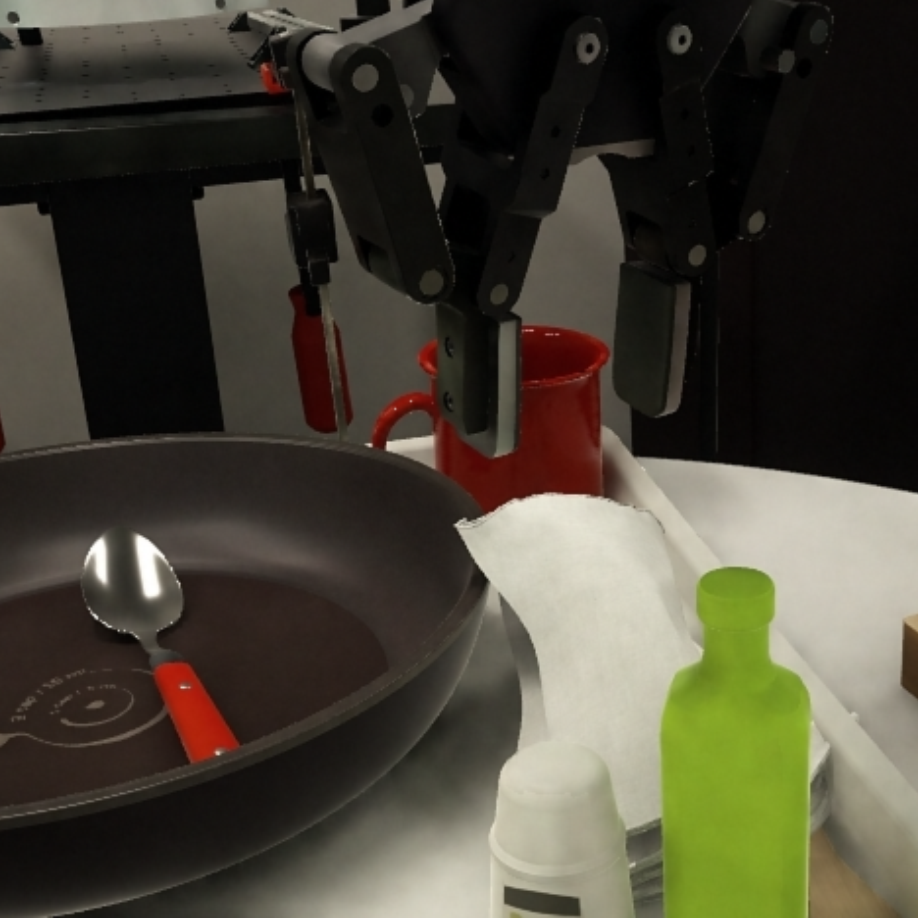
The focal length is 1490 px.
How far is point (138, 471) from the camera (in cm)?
68.7
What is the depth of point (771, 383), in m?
1.611
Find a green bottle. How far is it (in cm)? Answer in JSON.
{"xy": [728, 813], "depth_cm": 39.0}
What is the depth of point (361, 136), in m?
0.304
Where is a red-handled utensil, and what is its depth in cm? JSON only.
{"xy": [120, 577], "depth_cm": 63.8}
